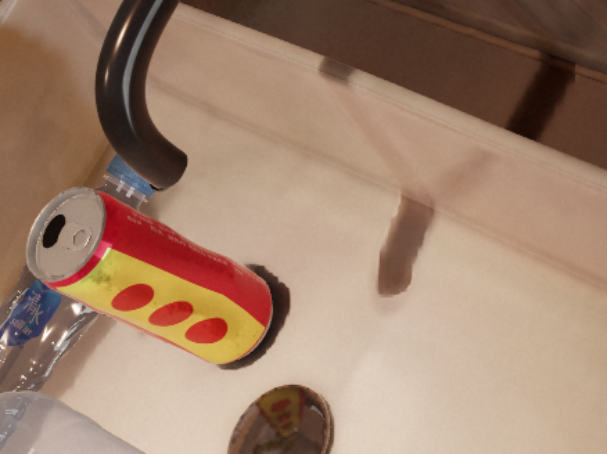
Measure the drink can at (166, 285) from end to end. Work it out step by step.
Real span: about 14.9 cm
Opposite edges: (36, 218), (264, 336)
Span in the image = sqrt((264 - 36)^2 + (336 - 218)^2) = 257 px
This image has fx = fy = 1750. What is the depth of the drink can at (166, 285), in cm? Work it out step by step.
Distance from the camera = focal length * real span / span in the image = 1750 * 14.9 / 257 = 101.5 cm
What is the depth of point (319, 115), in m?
1.00
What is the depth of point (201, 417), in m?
1.03
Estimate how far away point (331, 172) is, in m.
1.05
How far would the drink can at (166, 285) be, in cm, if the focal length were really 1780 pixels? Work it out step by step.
Distance from the camera = focal length * real span / span in the image = 1780 * 14.9 / 257 = 103.2 cm
